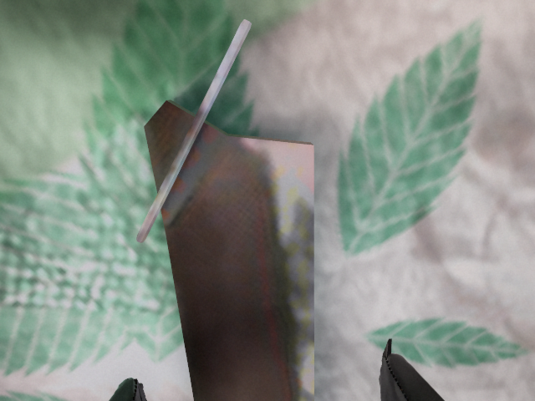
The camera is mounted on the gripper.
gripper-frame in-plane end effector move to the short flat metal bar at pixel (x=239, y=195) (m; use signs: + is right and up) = [-0.005, +0.041]
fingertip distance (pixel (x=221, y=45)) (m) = 0.079
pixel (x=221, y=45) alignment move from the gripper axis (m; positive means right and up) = [-0.008, +0.071]
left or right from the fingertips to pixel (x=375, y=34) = right
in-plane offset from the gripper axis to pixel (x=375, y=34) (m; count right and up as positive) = [+0.027, +0.073]
